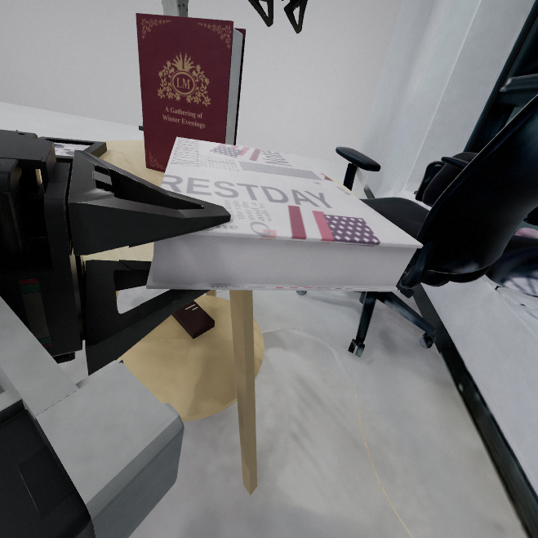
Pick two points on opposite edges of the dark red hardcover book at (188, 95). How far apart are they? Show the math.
Physical size ≈ 16.0 cm
Edges: (141, 92), (239, 100)
Apparent size = √((239 − 141)² + (100 − 92)²) = 98 px
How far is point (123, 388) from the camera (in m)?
0.067
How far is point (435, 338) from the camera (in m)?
1.151
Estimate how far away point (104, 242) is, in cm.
9.8
